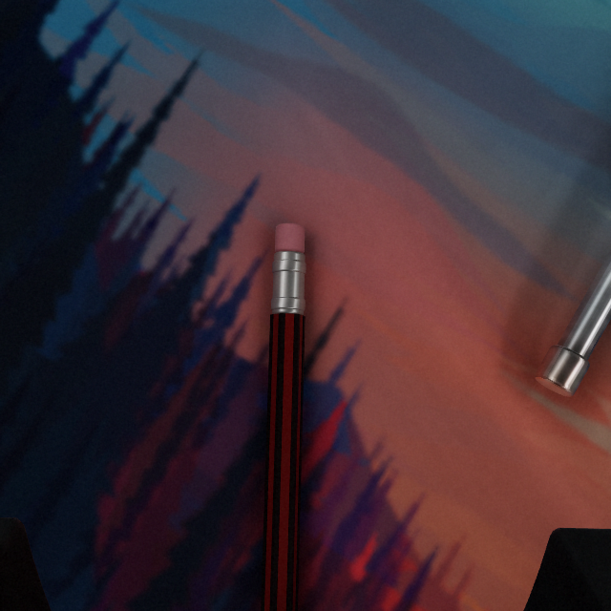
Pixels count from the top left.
range to the red pencil at pixel (286, 541) ... 0.151 meters.
range to the point at (236, 531) ... 0.157 meters.
range to the point at (460, 341) ... 0.159 meters.
range to the point at (190, 320) ... 0.164 meters.
range to the point at (3, 50) ... 0.168 meters.
range to the point at (325, 531) ... 0.158 meters.
distance from camera to the point at (207, 249) ... 0.166 meters.
the point at (462, 52) camera range ... 0.173 meters.
